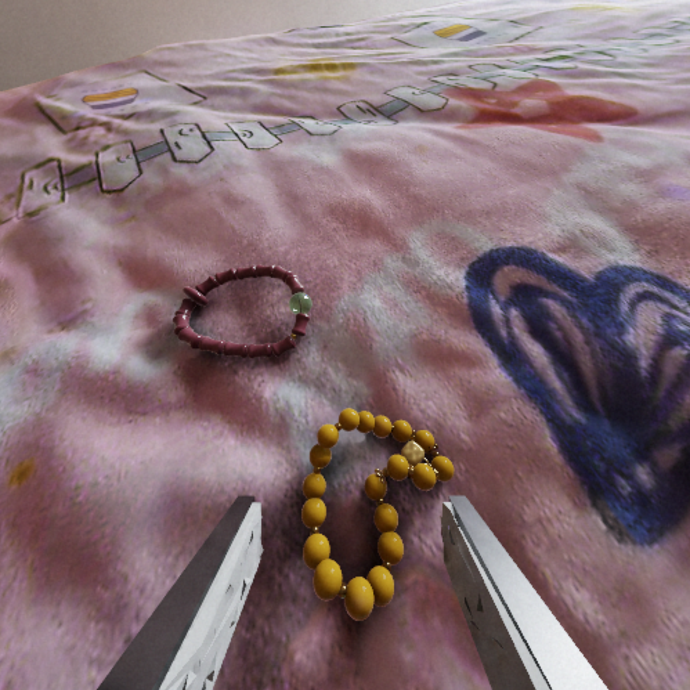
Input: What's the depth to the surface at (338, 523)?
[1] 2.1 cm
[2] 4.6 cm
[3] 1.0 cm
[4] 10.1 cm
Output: 4
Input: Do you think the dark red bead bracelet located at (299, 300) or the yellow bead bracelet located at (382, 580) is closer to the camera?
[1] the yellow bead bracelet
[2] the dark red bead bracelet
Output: 1
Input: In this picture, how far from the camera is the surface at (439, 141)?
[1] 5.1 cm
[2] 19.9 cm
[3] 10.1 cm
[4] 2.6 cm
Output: 2
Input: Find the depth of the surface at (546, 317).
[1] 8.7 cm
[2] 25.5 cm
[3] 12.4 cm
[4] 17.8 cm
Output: 3
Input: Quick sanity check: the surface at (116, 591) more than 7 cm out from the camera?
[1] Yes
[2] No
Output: 1
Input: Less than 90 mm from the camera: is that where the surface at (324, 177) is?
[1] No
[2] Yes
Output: 1
